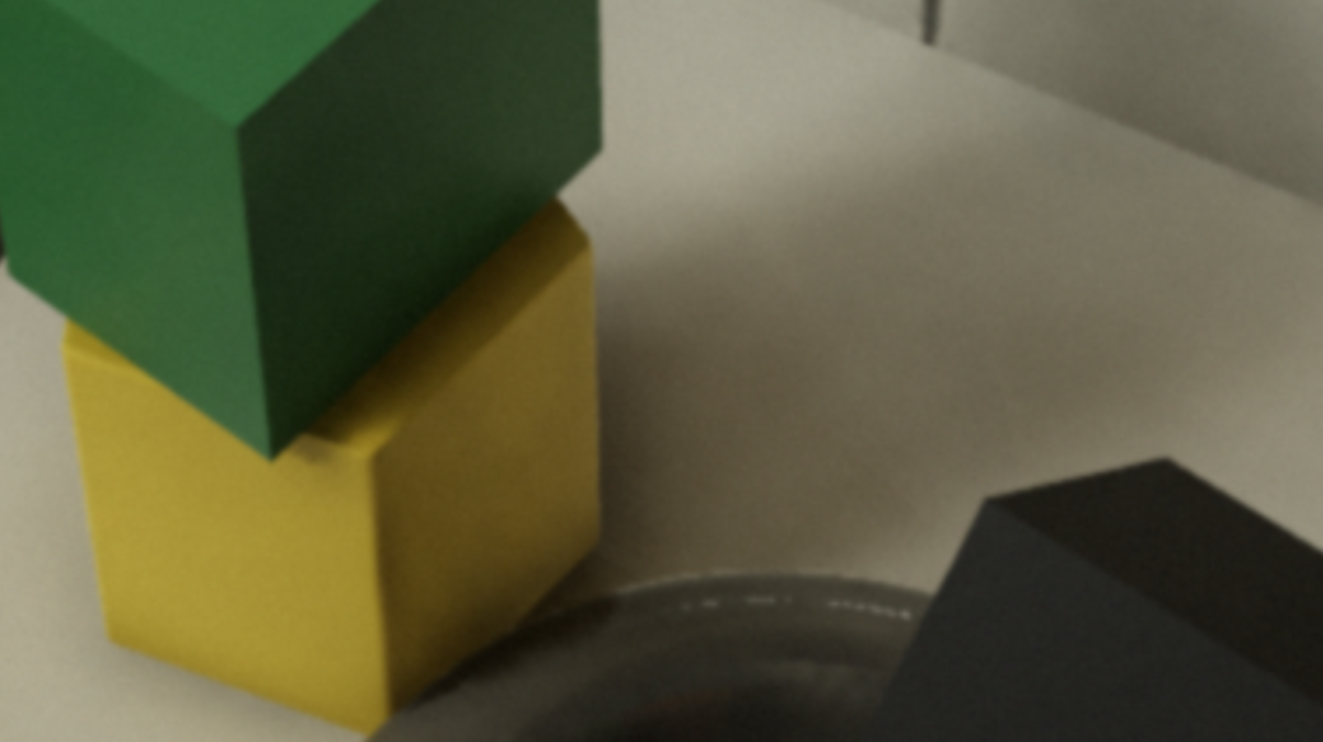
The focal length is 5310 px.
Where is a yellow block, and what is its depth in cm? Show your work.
Pixel: (330, 593)
Edge pixels: (94, 558), (597, 431)
Apparent span = √((597 − 94)² + (558 − 431)²) = 519 px
Real span ≈ 4.0 cm
Depth = focal length × real span ÷ apparent span = 5310 × 4.0 ÷ 519 = 40.9 cm
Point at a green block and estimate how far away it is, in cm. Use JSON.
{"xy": [246, 89], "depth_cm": 35.3}
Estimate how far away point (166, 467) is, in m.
0.396
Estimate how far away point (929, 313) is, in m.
0.437
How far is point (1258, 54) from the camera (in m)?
0.432
